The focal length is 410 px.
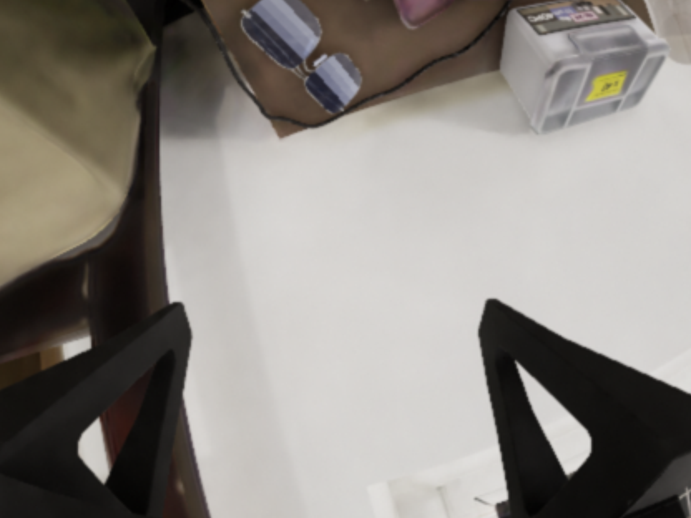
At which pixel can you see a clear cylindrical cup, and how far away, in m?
(690, 42), 0.257 m

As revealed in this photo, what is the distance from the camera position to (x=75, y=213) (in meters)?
0.227

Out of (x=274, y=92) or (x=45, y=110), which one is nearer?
(x=45, y=110)

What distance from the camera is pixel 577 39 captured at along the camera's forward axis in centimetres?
25.0

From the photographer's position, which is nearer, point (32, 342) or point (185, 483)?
point (185, 483)

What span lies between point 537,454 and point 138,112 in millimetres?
360

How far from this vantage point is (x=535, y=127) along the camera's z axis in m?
0.318

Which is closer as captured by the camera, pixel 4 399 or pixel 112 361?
pixel 4 399

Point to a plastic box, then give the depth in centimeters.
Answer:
[580, 60], 24.5 centimeters

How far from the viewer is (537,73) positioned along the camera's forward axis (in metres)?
0.280

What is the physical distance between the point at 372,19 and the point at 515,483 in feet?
0.979

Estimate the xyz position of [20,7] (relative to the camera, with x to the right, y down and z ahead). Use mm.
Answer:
(-202, -156, 161)

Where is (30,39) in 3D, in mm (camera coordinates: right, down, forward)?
(-193, -134, 171)

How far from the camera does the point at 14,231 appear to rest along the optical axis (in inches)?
8.81

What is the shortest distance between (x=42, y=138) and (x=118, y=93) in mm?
106

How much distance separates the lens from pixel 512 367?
0.105 meters

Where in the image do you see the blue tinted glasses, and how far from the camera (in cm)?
[298, 35], 25.1 cm

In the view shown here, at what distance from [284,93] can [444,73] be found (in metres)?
0.149

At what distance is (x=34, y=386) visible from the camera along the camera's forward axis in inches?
2.28

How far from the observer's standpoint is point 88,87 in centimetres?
23.2
